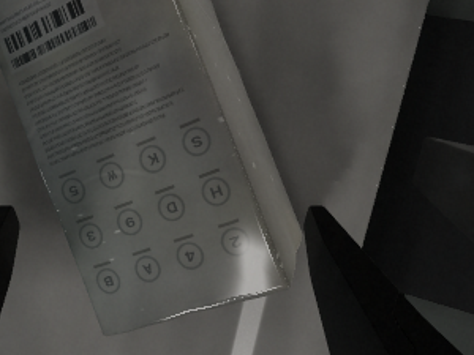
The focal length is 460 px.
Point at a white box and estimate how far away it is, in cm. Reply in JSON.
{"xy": [109, 163], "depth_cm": 20.6}
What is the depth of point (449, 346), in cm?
9.3
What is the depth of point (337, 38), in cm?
24.8
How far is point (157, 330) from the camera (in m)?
0.301
